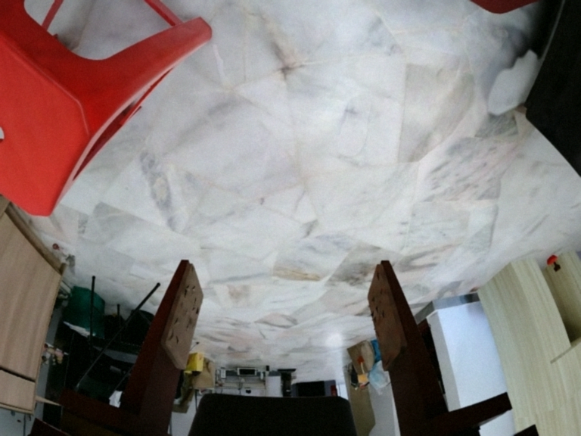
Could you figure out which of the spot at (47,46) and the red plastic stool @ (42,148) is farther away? The more distant is the red plastic stool @ (42,148).
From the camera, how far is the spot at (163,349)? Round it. The depth is 8 cm.
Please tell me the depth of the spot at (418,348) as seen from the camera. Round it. It's roughly 7 cm from the lens.
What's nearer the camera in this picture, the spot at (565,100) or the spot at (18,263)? The nearer one is the spot at (565,100).
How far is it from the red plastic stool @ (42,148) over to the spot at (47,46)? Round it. My estimate is 13 cm.
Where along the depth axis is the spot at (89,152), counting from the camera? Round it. Roughly 49 cm from the viewpoint.
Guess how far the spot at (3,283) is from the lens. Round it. Close to 69 cm.
